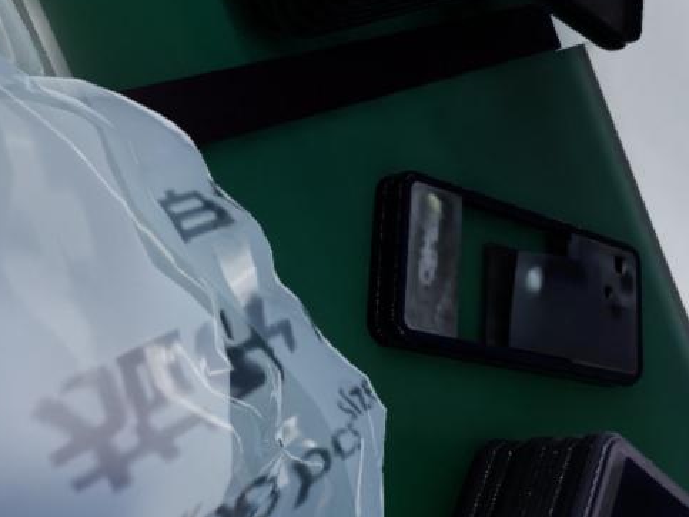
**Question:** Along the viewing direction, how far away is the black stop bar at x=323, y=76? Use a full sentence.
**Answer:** The camera sees the black stop bar at x=323, y=76 at a depth of 32 cm.

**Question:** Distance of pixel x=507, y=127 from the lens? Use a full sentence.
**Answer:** The distance from the camera to pixel x=507, y=127 is 40 cm.

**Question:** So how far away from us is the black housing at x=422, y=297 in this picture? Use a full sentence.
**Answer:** The black housing at x=422, y=297 appears at a camera distance of 33 cm.

